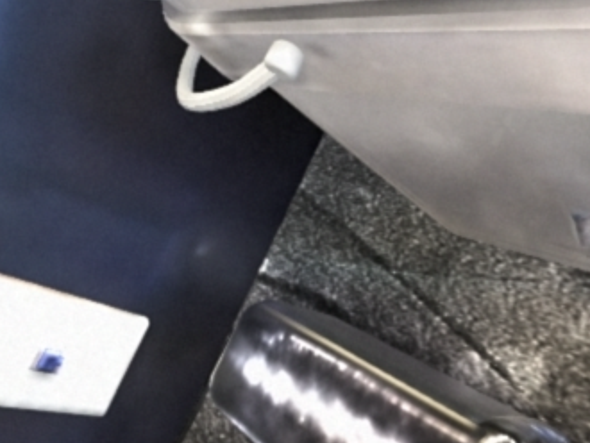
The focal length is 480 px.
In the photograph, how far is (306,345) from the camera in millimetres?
231

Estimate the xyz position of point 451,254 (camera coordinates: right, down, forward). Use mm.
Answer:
(102, 21, 312)

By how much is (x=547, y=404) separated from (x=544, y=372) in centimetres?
1.6

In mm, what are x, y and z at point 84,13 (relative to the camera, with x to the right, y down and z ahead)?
(-116, -115, 272)

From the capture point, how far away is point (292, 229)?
402 mm

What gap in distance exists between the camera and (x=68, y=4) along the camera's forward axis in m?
0.265

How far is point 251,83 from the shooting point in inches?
5.56

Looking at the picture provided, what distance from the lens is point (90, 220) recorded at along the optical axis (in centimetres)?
30.0

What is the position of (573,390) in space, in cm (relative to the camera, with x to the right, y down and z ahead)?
(14.4, 8.7, 24.5)

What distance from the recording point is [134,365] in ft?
1.138

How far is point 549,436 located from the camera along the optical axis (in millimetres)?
197

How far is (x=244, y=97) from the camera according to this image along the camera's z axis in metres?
0.147

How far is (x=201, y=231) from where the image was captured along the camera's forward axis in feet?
1.186
